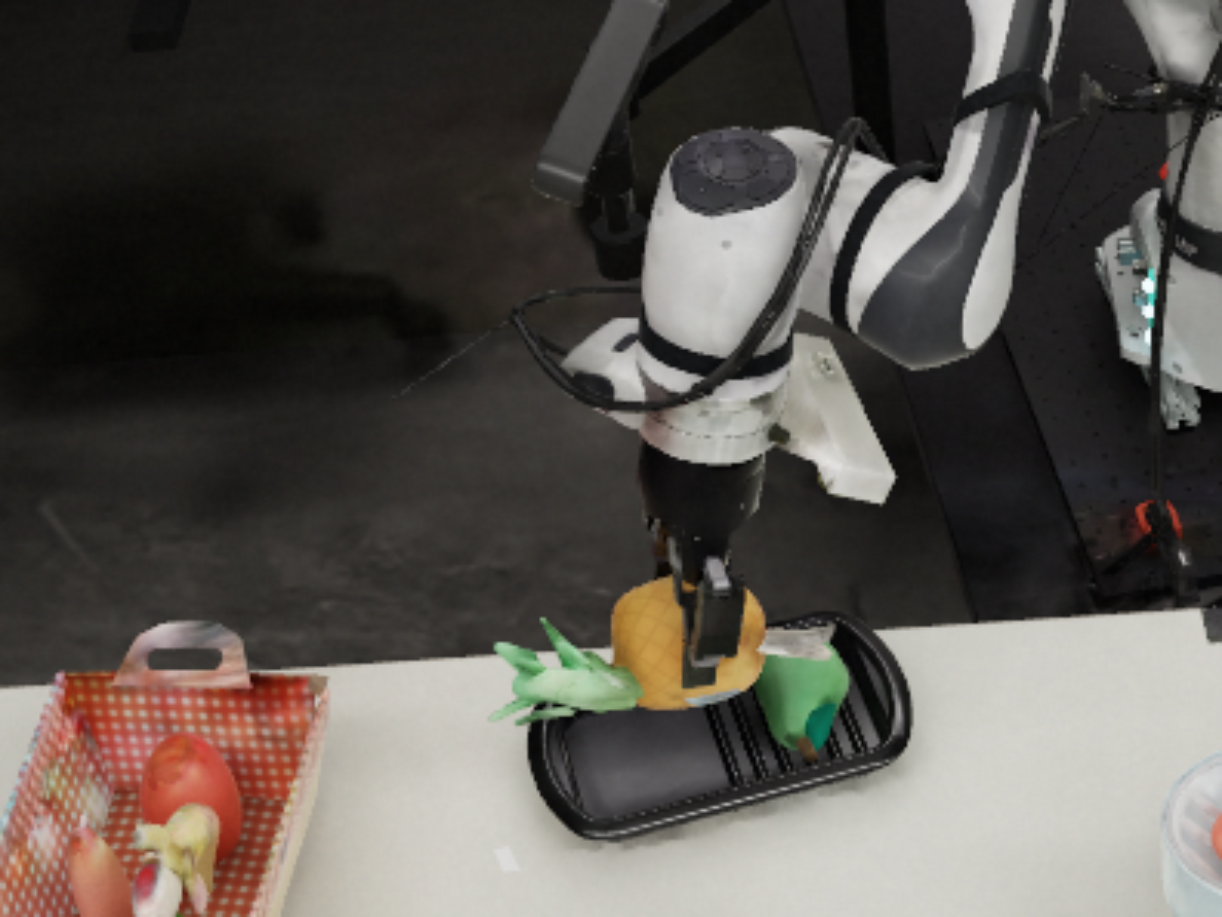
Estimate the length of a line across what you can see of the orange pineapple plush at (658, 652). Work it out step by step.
Physical span ~ 8.0 cm
Endpoints: (651, 580), (664, 709)
Apparent span = sqrt((664 - 651)**2 + (709 - 580)**2) = 130 px
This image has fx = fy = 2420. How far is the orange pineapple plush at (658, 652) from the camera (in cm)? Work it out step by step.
Depth = focal length * physical span / apparent span = 2420 * 8.0 / 130 = 148.9 cm
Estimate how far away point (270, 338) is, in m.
3.269
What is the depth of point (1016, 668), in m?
1.680
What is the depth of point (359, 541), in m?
2.957
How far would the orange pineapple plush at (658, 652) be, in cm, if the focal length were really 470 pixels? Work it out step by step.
Depth = focal length * physical span / apparent span = 470 * 8.0 / 130 = 28.9 cm
